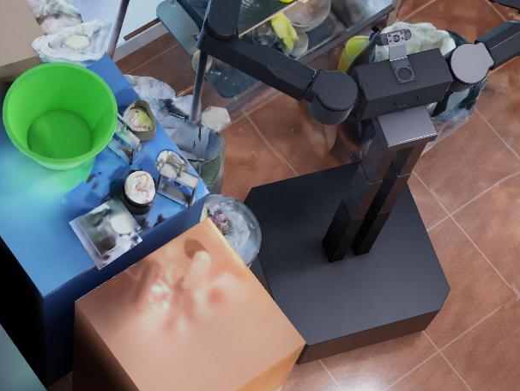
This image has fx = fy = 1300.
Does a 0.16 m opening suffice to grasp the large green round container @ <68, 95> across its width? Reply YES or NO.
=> NO.
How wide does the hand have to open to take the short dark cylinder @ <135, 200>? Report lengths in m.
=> About 0.09 m.
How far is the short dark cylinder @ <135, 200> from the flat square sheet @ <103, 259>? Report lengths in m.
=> About 0.19 m.
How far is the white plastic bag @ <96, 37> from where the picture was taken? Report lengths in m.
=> About 3.93 m.
